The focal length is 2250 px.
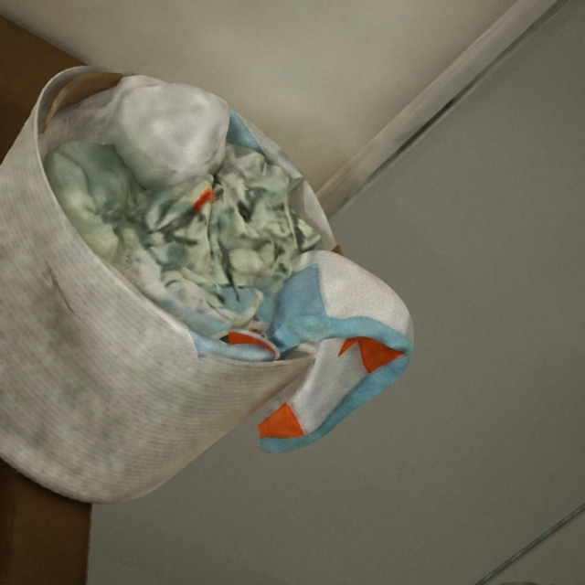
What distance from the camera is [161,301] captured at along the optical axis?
93.95 inches

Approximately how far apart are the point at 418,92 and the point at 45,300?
0.694 meters

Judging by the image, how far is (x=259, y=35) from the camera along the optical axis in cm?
284.7

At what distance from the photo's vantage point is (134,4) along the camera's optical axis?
280.3 centimetres

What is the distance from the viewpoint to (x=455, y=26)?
2.846m

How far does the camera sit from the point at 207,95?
2538 millimetres

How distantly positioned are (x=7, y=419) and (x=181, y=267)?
10.88 inches

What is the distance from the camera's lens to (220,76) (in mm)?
2895

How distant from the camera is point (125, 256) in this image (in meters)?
2.460

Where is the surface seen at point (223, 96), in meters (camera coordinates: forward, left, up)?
(2.921, 0.090, 0.255)

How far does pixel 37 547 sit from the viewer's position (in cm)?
253.1

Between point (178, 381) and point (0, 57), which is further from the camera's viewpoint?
point (0, 57)

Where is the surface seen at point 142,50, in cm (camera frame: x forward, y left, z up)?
(286.0, 19.1, 30.8)

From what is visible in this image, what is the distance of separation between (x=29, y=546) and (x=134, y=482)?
144 mm

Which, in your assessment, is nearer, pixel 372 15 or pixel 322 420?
pixel 322 420

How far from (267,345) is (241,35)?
1.792ft

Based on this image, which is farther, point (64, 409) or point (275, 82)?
point (275, 82)
